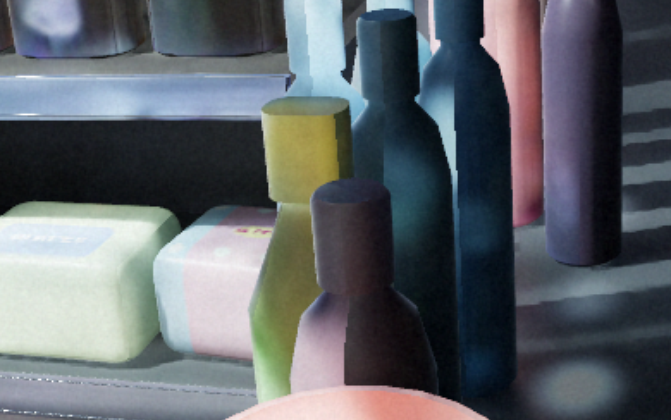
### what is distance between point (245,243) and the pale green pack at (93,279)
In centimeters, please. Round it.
I'd say 14 centimetres.

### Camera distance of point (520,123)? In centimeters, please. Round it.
It's roughly 71 centimetres from the lens.

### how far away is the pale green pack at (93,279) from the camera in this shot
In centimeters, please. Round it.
Maybe 111 centimetres.

